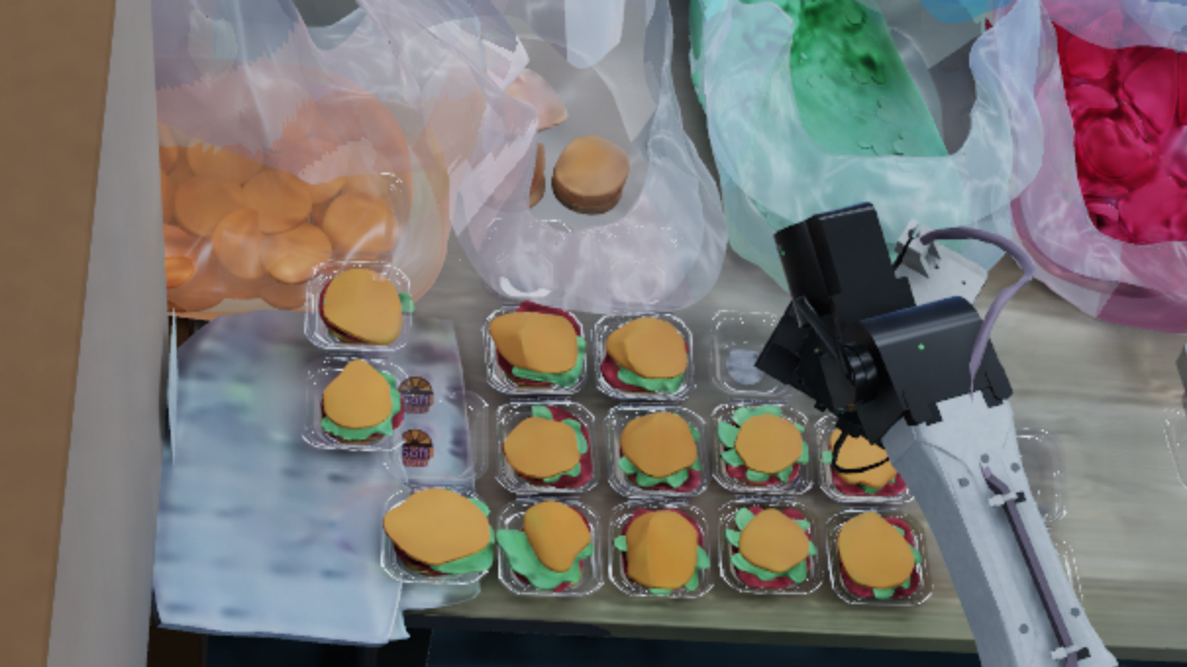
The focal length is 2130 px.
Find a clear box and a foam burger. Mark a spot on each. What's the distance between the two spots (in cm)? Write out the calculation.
Clear box: at (919, 546), depth ≈ 164.9 cm
Foam burger: at (369, 305), depth ≈ 162.7 cm
Gap in the image plane ≈ 46.2 cm
Depth gap = 164.9 - 162.7 = 2.2 cm
Straight-line distance = √(gap in the image plane² + depth gap²) = √(46.2² + 2.2²) = 46.3 cm
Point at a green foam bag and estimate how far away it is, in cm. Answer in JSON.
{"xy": [932, 140], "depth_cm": 183.2}
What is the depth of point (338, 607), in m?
1.547
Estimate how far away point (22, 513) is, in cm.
91.6
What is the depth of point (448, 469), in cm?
162.4
